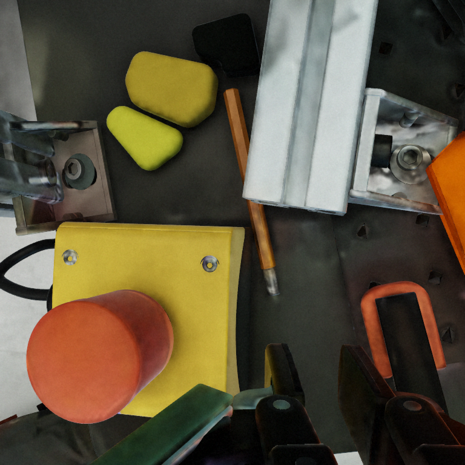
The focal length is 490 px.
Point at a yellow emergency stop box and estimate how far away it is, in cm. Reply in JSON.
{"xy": [191, 305], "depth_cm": 18.5}
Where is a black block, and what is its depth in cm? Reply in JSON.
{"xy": [229, 40], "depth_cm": 22.7}
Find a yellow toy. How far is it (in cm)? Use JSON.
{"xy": [132, 126], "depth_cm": 23.9}
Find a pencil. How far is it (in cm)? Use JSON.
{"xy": [272, 287], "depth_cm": 23.1}
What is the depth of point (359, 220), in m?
0.22
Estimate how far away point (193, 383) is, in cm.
18.6
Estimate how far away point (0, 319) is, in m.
1.10
